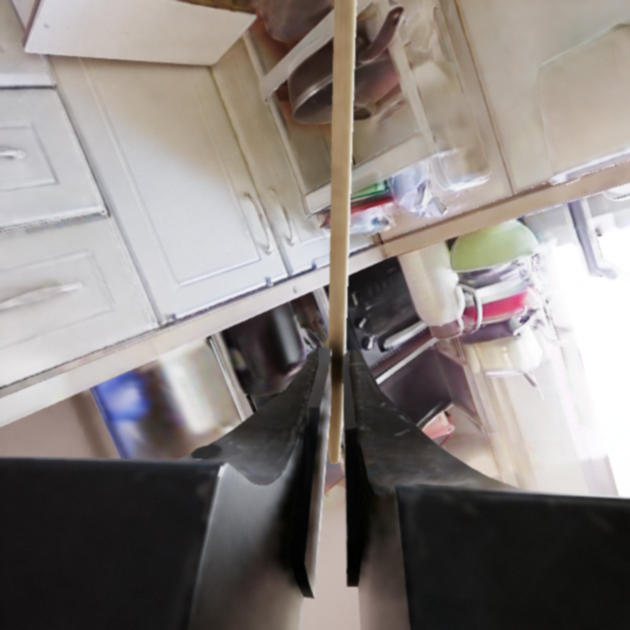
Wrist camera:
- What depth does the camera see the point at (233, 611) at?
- 36 mm
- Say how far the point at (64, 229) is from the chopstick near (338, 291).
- 727 mm
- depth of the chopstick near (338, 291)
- 135 mm
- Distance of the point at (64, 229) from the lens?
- 721 mm
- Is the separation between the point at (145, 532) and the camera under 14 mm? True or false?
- false
